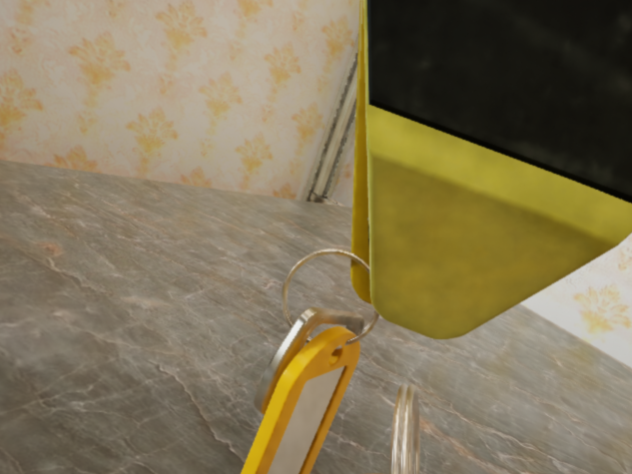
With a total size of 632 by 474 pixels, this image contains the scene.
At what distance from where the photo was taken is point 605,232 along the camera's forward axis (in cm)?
5.9

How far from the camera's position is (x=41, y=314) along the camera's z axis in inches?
10.46

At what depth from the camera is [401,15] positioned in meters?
0.059

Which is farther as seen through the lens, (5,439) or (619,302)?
(619,302)

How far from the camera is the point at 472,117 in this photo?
2.34 inches

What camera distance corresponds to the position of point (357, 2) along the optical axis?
2.360ft

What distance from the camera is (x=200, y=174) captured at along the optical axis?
69.0 centimetres

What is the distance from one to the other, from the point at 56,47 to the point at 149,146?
138 millimetres

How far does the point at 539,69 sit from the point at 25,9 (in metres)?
0.570

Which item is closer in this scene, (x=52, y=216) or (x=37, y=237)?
(x=37, y=237)

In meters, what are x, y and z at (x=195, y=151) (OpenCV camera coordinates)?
(-0.147, -0.108, 0.672)

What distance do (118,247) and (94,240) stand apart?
1.5 centimetres

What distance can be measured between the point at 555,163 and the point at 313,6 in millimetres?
688

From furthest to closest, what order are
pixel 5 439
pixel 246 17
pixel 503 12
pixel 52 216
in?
pixel 246 17, pixel 52 216, pixel 5 439, pixel 503 12

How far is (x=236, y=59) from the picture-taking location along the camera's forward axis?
651 millimetres

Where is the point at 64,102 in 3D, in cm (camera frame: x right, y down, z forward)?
(-25.3, -13.8, 56.3)

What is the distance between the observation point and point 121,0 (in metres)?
0.552
